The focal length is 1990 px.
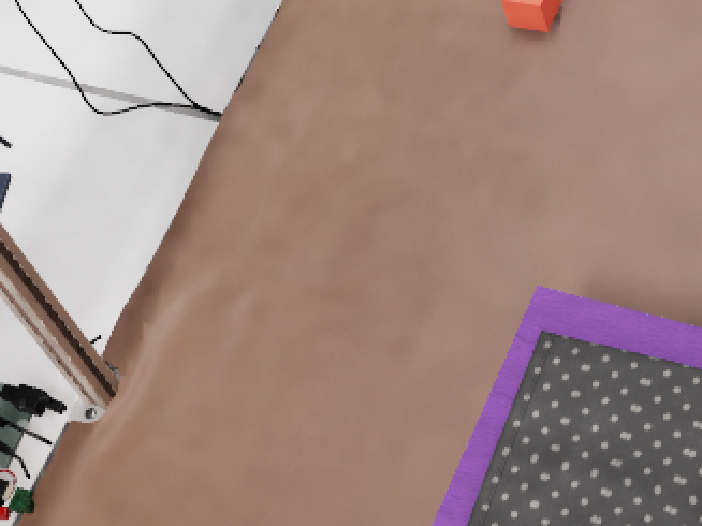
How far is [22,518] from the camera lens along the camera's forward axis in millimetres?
2586

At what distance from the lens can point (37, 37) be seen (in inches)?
119.07

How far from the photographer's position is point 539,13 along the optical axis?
108.20 inches

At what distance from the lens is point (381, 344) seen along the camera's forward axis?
8.476 ft

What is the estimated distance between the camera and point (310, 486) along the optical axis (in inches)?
98.49

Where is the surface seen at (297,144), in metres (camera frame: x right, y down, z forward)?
(-0.075, -0.165, 2.789)

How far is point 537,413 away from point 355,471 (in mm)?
272

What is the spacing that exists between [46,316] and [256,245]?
371 mm

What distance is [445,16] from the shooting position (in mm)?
2842

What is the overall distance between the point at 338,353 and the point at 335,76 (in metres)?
0.453

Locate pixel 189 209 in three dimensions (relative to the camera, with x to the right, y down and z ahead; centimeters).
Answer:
(-22.2, -7.4, 277.3)

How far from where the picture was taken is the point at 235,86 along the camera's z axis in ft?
9.444

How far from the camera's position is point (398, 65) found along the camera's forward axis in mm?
2815

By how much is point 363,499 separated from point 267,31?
31.04 inches

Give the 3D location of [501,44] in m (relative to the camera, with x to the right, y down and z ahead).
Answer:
(0.211, -0.308, 2.791)

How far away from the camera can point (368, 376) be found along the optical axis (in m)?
2.563
